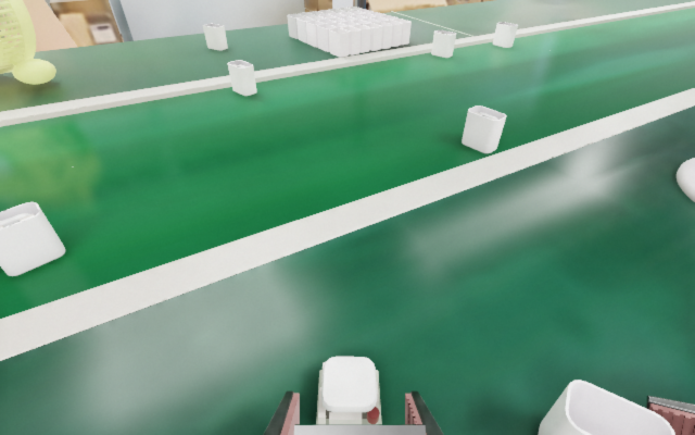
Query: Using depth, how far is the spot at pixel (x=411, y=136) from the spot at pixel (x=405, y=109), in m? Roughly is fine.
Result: 0.09 m
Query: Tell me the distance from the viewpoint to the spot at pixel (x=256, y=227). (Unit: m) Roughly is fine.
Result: 0.36 m
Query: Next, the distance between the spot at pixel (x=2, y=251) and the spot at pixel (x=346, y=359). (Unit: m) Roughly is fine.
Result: 0.29 m
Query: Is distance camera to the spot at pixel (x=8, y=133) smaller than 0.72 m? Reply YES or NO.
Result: YES
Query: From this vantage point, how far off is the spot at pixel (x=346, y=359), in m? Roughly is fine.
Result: 0.22 m
